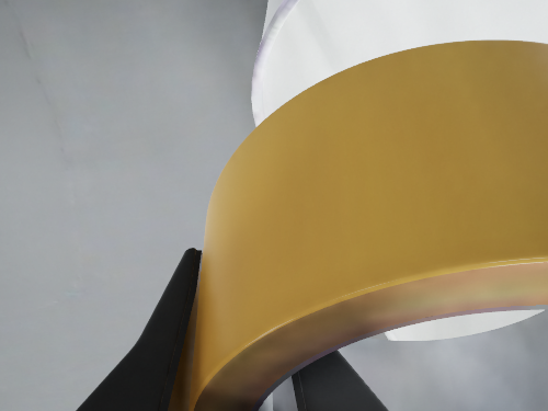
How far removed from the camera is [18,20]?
0.225 m

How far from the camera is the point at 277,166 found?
8.6cm

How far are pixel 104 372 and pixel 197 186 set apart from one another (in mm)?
201

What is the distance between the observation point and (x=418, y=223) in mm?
66

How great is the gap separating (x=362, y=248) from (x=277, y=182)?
0.021m

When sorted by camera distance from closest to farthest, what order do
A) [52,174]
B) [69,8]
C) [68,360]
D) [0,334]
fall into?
[69,8] < [52,174] < [0,334] < [68,360]

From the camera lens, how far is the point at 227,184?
0.099 m

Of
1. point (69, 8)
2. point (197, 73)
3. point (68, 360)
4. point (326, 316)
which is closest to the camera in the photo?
point (326, 316)

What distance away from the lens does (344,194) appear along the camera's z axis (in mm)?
74

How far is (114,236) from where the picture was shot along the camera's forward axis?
31.9 cm

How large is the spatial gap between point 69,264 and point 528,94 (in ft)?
0.989

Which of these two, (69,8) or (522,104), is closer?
(522,104)

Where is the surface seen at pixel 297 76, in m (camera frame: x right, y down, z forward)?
(0.008, -0.042, 0.192)

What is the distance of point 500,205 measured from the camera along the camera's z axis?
2.55 inches

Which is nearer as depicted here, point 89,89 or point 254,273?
point 254,273

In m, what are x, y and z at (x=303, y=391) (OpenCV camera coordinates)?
(0.004, 0.024, 0.077)

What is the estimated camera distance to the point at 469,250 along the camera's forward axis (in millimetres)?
62

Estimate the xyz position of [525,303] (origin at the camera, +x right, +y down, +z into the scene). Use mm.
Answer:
(27, 10, 66)

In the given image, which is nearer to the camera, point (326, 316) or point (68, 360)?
point (326, 316)

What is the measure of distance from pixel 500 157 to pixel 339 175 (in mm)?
19

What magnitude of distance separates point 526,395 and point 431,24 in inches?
5.94

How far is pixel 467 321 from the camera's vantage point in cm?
27.3
